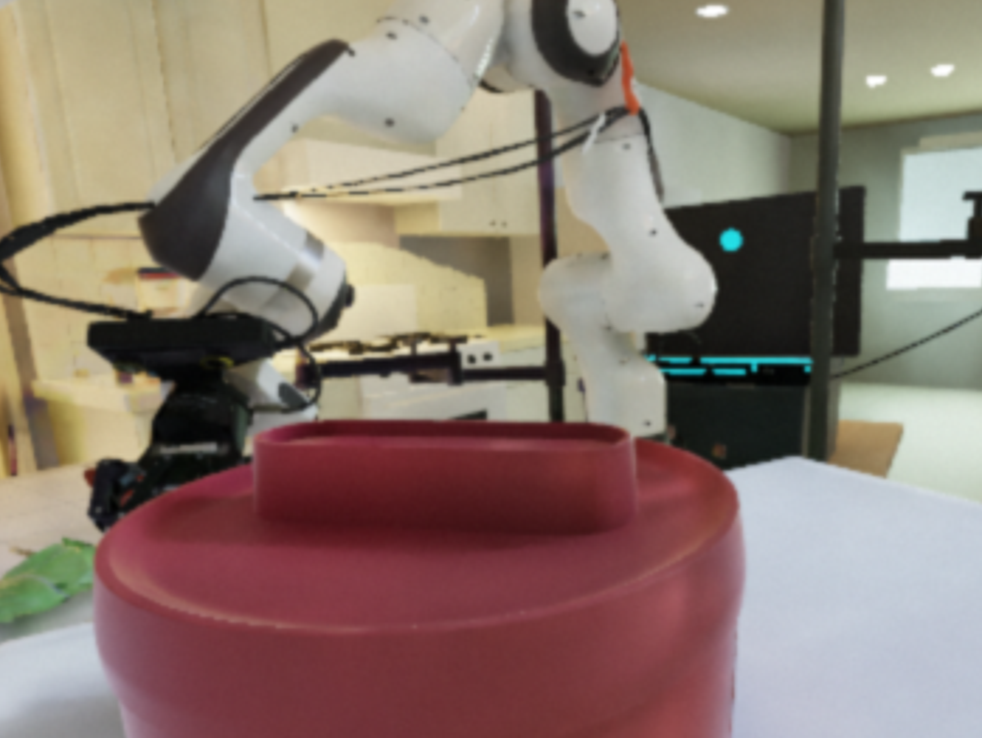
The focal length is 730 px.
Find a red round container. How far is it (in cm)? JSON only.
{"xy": [341, 657], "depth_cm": 9.2}
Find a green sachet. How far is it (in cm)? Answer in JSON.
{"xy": [49, 559], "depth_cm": 76.2}
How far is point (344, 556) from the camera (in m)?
0.125
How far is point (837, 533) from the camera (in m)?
0.286
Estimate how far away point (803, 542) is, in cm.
27.8
